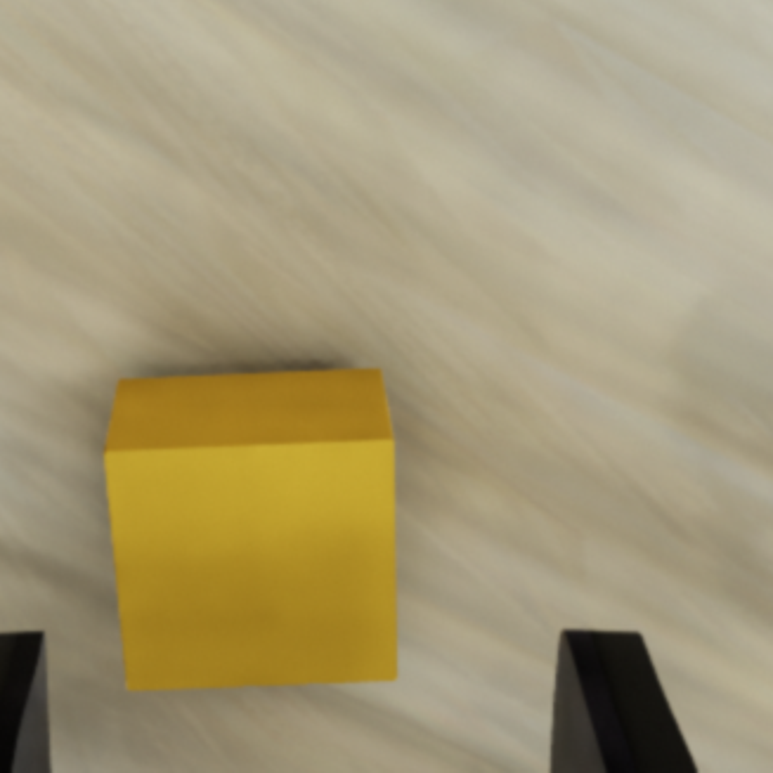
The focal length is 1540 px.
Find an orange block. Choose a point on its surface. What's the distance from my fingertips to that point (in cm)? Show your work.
Where the fingertips would meet: at (301, 693), depth ≈ 14.9 cm
Orange block: at (291, 599), depth ≈ 17.7 cm
Forward = object depth - fingertip depth = 17.7 - 14.9 = 2.8 cm
Right of the fingertips ≈ 0.0 cm
Down from the fingertips ≈ -0.5 cm
Distance = √(forward² + right² + down²) = √(2.8² + 0.0² + (-0.5)²) = 2.8 cm
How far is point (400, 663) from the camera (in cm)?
20.9
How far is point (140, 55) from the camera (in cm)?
17.6
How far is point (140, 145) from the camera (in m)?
0.181
